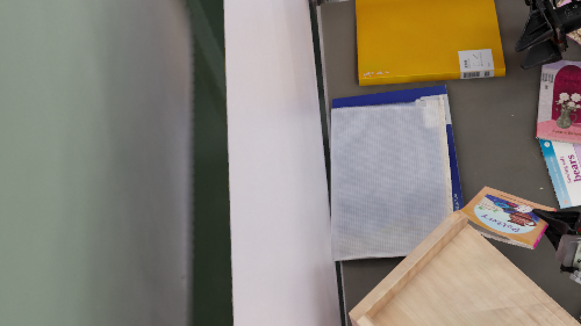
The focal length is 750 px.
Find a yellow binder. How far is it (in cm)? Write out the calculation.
Pixel: (415, 19)
Endpoints: (356, 40), (499, 30)
Size in pixels = sqrt((499 - 356)**2 + (40 - 30)**2) = 143 px
Real size ~ 31.3 cm
Distance = focal length * real size / size in pixels = 750 * 31.3 / 143 = 164.2 cm
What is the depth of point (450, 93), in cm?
159.5
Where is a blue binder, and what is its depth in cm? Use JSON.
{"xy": [350, 102], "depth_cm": 159.1}
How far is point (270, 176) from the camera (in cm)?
72.1
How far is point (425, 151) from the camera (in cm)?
151.3
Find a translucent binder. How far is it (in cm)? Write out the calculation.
Pixel: (386, 216)
Endpoints: (331, 182), (450, 173)
Size in pixels = sqrt((450 - 331)**2 + (182 - 173)**2) = 119 px
Real size ~ 23.8 cm
Distance = focal length * real size / size in pixels = 750 * 23.8 / 119 = 150.0 cm
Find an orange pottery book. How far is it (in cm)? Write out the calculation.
Pixel: (513, 225)
Endpoints: (466, 205), (544, 230)
Size in pixels = sqrt((544 - 466)**2 + (230 - 205)**2) = 82 px
Real size ~ 13.2 cm
Distance = focal length * real size / size in pixels = 750 * 13.2 / 82 = 120.7 cm
